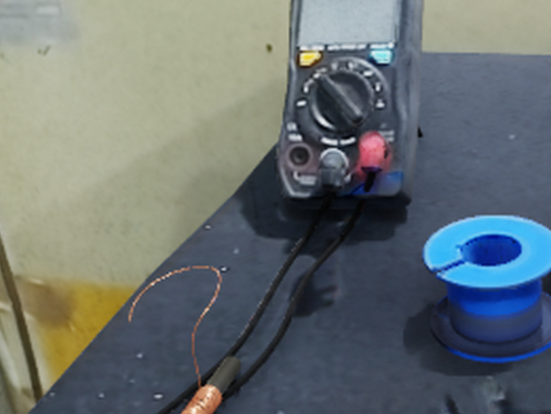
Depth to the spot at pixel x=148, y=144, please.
834 mm
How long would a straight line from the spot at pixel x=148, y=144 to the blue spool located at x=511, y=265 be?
454 mm
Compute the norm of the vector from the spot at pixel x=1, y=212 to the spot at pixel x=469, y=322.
589 mm
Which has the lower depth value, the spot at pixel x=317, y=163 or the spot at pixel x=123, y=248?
the spot at pixel x=317, y=163
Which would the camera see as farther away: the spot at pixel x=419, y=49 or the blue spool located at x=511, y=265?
the spot at pixel x=419, y=49
